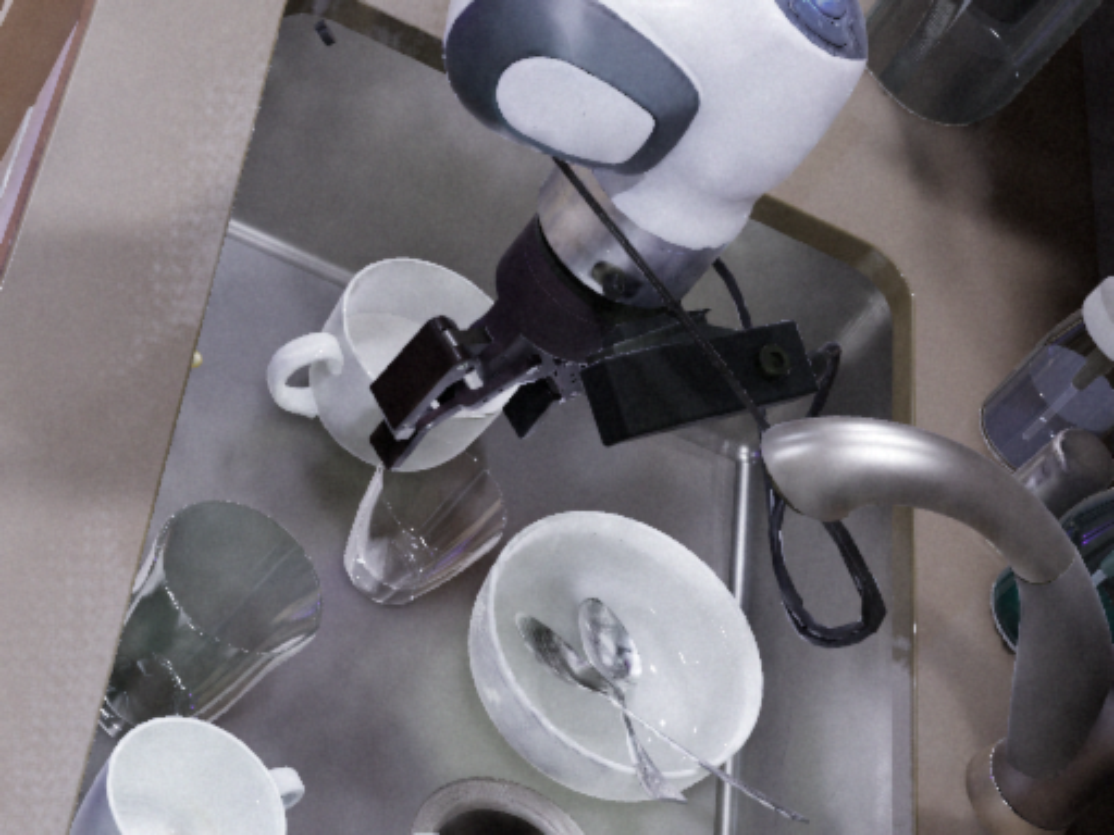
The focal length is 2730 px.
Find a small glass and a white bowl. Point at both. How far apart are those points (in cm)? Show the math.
Small glass: at (453, 520), depth ≈ 148.7 cm
White bowl: at (669, 618), depth ≈ 150.0 cm
Difference across the image ≈ 13.0 cm
Depth difference = 150.0 - 148.7 = 1.3 cm
Total distance = √(difference across the image² + depth difference²) = √(13.0² + 1.3²) = 13.1 cm
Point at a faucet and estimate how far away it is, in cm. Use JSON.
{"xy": [1058, 675], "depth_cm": 124.1}
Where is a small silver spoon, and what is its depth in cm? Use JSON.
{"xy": [638, 755], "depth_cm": 141.7}
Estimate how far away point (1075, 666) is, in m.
1.236
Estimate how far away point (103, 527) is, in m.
1.167
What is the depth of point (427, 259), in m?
1.604
